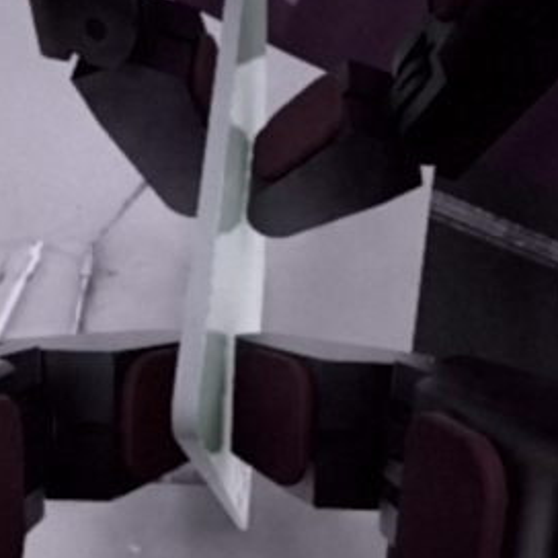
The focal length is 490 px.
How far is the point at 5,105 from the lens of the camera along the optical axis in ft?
1.426

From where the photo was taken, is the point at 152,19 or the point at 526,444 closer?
the point at 526,444

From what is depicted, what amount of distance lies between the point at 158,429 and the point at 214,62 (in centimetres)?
10.4

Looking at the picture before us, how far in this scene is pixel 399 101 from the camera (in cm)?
15.0

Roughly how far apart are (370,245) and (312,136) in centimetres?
36.7

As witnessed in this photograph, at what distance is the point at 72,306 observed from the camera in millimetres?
368

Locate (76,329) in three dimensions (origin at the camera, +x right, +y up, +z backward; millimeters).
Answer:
(-147, -38, -347)

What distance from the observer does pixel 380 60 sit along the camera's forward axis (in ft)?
4.878

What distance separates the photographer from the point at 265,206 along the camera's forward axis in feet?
0.534

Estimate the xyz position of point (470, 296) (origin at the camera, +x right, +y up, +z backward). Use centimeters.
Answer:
(52.8, -6.3, -143.1)

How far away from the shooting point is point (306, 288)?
1.493 ft

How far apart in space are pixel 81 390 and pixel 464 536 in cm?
7.5

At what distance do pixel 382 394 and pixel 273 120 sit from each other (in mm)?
104

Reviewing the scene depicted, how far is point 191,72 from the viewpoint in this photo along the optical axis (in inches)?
5.40

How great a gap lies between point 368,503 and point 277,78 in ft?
1.757

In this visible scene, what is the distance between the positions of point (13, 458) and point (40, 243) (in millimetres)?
356

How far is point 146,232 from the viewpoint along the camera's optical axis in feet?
1.390

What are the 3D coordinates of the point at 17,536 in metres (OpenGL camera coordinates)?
(-0.039, -0.038, -0.065)

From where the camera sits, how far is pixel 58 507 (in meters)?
0.296
